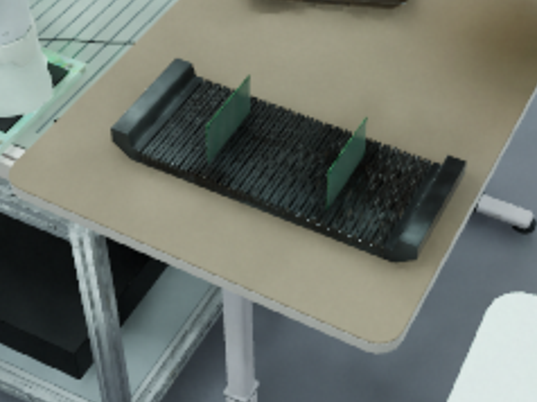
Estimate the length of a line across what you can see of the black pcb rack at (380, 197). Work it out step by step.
Physical size: about 48.1 cm
Edges: (133, 105), (441, 216)
Size in the image = sqrt((441 - 133)^2 + (216 - 105)^2) = 327 px
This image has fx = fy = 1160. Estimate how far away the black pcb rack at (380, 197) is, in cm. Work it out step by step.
Depth = focal length * physical size / size in the image = 1160 * 48.1 / 327 = 170.6 cm
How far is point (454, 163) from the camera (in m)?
1.64
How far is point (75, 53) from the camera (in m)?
2.06
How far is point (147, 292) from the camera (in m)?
2.48
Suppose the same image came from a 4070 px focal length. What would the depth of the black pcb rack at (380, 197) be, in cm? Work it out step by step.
Depth = focal length * physical size / size in the image = 4070 * 48.1 / 327 = 598.7 cm
